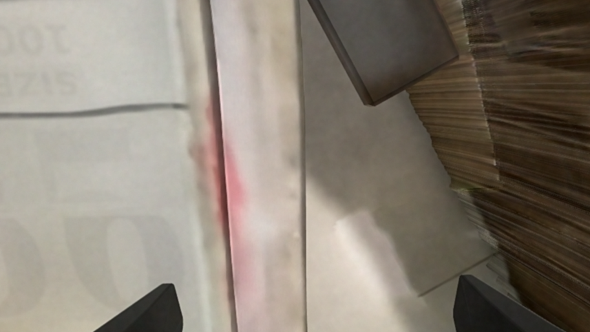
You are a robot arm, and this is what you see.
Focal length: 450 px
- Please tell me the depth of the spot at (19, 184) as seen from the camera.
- 21.0 cm.
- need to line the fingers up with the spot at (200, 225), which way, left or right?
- Left.
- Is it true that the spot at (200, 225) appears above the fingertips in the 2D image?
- Yes.
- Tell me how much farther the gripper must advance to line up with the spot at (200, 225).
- 9.2 cm.
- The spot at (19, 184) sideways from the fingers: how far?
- 13.5 cm to the left.
